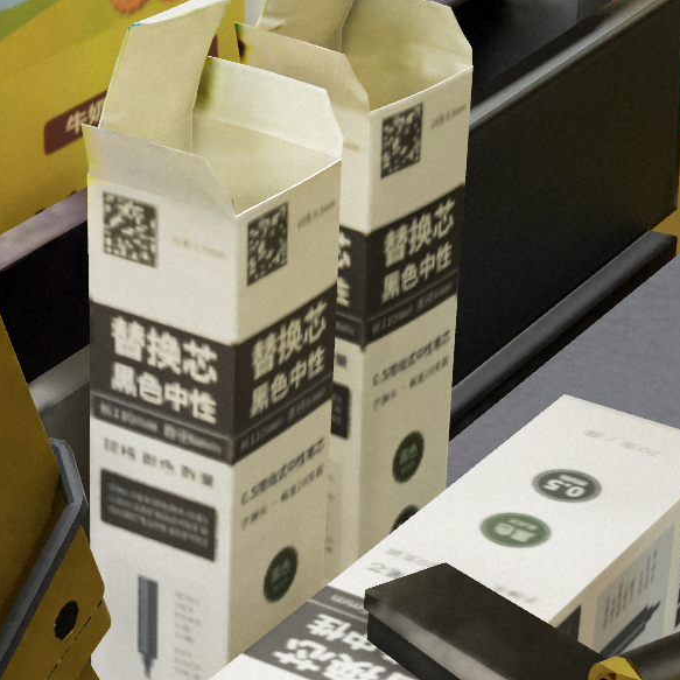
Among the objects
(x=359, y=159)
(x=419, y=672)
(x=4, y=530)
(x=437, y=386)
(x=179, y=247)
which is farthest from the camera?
(x=437, y=386)

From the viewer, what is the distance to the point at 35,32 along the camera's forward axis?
86.1 cm

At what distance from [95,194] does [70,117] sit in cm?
20.1

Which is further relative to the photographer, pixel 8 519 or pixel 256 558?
pixel 256 558

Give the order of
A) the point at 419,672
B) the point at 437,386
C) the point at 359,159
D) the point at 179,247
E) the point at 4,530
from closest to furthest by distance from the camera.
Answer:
the point at 4,530, the point at 419,672, the point at 179,247, the point at 359,159, the point at 437,386

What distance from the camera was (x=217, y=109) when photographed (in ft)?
2.369

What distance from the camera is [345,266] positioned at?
753 mm

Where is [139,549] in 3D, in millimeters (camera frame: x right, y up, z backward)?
(-52, -55, -732)

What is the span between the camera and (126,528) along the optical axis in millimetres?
731

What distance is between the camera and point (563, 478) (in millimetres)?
639

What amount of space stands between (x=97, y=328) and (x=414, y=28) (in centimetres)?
12.9

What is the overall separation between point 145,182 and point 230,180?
1.96 inches

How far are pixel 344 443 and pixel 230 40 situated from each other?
0.751 ft

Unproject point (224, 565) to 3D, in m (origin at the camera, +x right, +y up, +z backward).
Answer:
(-0.030, -0.058, -0.717)

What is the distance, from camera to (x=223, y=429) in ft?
2.292

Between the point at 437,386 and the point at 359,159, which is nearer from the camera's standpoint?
the point at 359,159

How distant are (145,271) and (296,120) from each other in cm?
5.6

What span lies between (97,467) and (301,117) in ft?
0.348

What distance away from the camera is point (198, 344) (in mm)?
693

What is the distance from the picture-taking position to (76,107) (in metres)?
0.891

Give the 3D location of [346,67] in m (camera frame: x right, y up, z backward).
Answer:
(0.002, 0.071, -0.725)

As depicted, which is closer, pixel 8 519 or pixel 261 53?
pixel 8 519

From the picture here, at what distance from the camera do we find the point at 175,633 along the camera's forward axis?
0.736m
